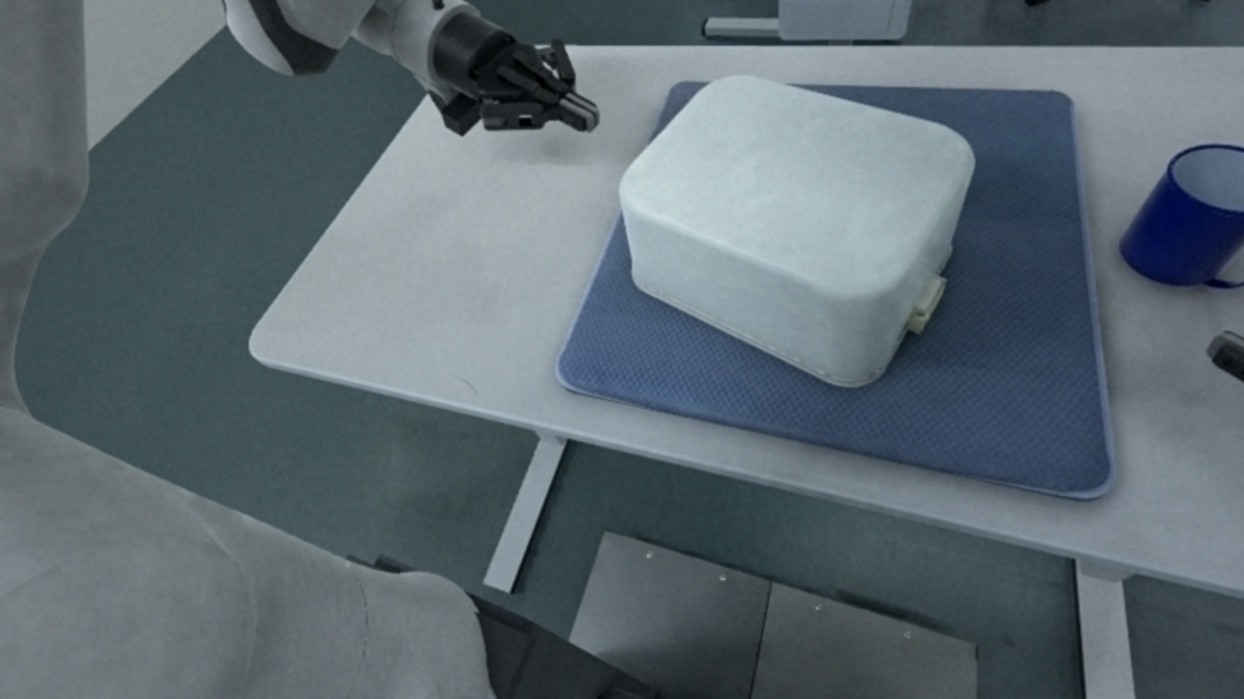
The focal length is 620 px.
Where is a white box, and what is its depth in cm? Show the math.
Location: (791, 173)
Edges: (619, 186), (943, 268)
Span in the image = sqrt((943 - 619)^2 + (268 - 186)^2) = 334 px
Actual span: about 26.9 cm
Depth = focal length * actual span / span in the image = 620 * 26.9 / 334 = 49.9 cm
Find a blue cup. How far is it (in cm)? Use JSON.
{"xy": [1208, 226], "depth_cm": 45.6}
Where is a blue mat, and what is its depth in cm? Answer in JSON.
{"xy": [957, 399], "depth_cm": 47.1}
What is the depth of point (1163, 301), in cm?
50.5
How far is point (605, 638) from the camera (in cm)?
106.8
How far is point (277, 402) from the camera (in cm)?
159.8
